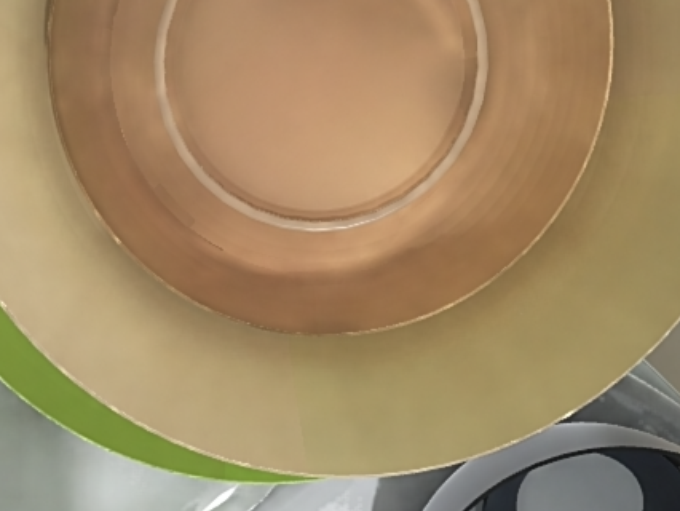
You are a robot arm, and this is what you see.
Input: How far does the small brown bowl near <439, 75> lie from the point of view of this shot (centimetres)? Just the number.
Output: 35.7
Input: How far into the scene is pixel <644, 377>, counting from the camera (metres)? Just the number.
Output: 0.752
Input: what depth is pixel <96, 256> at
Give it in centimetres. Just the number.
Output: 32.5
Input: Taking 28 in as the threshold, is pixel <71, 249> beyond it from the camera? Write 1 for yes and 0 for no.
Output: 0
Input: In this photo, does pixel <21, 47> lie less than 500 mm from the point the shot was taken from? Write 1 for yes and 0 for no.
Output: 1
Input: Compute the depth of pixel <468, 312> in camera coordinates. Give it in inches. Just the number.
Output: 13.4
